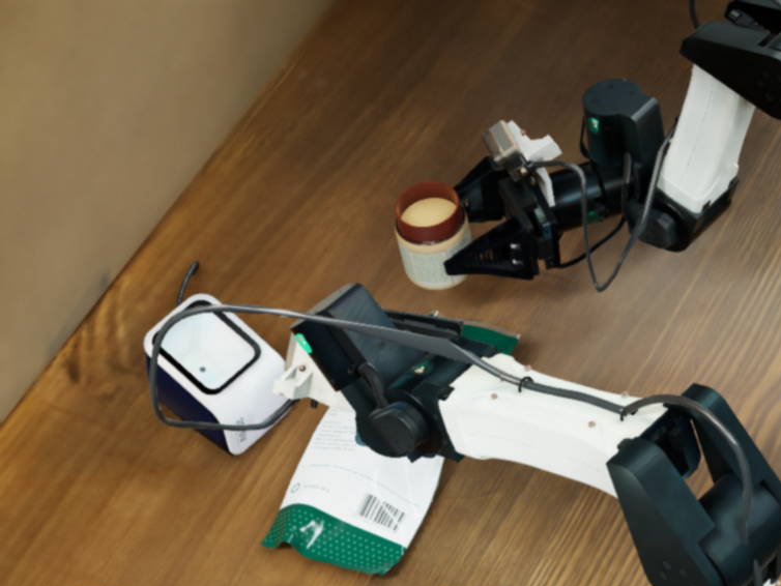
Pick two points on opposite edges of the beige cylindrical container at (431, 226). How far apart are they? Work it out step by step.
True size ≈ 10.0 cm
Endpoints: (420, 183), (447, 288)
Apparent size = sqrt((447 - 420)^2 + (288 - 183)^2) = 108 px
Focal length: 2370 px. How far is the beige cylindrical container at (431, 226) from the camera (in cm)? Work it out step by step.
Depth = focal length * true size / apparent size = 2370 * 10.0 / 108 = 219.4 cm
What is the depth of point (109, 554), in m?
2.059
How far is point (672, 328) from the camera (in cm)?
225.1
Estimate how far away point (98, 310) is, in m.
2.266
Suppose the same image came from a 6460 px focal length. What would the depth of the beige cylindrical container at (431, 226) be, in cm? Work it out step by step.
Depth = focal length * true size / apparent size = 6460 * 10.0 / 108 = 598.1 cm
